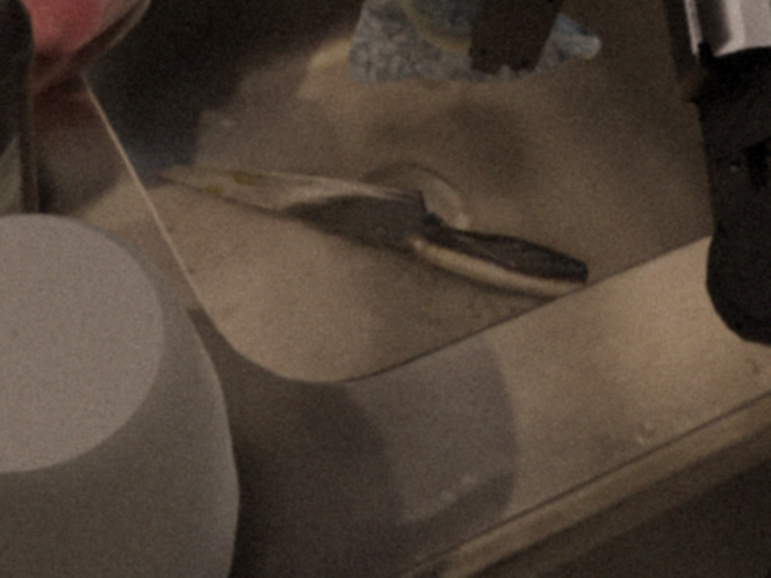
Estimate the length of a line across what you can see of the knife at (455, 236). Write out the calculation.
Physical span ~ 26.5 cm
Edge pixels: (243, 169), (587, 279)
Span in the image = sqrt((587 - 243)**2 + (279 - 169)**2) = 361 px
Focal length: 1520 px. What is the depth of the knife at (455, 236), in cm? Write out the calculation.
Distance from the camera = focal length * physical span / span in the image = 1520 * 26.5 / 361 = 111.6 cm
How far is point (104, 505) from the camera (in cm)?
61.2
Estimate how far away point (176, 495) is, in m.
0.648
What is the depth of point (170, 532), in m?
0.656
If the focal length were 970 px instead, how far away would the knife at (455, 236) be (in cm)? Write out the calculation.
Distance from the camera = focal length * physical span / span in the image = 970 * 26.5 / 361 = 71.2 cm
